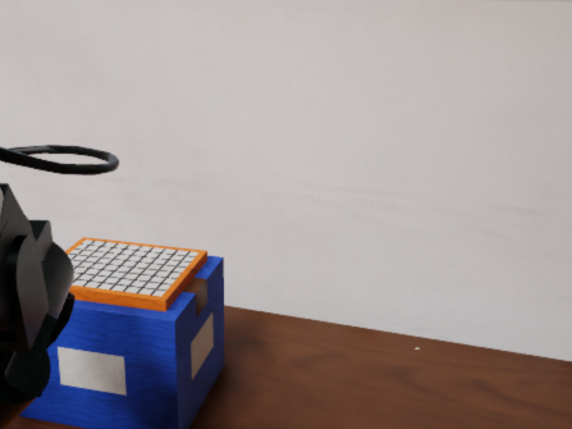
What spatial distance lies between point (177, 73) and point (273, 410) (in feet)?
1.173

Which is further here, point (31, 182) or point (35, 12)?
point (31, 182)

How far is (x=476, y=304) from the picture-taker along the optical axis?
771 millimetres

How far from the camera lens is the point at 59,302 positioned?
45.7 centimetres

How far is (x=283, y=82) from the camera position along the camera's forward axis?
75.1 cm

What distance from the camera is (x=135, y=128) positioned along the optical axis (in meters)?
0.816

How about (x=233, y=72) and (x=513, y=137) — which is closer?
(x=513, y=137)

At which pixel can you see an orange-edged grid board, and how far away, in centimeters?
[97,265], 64.8 centimeters

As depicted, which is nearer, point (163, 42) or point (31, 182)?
point (163, 42)

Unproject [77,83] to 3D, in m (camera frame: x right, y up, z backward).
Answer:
(-0.234, 0.146, -0.818)

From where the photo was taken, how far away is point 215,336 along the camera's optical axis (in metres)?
0.695

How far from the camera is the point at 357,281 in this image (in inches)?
31.50

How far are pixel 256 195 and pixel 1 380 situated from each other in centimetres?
45.0

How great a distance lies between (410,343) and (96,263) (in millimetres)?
338

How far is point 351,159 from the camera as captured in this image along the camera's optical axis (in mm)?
758

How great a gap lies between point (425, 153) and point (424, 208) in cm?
5.7

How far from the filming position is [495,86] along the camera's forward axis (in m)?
0.697

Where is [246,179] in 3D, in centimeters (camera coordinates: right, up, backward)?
(-4.3, 3.7, -79.8)
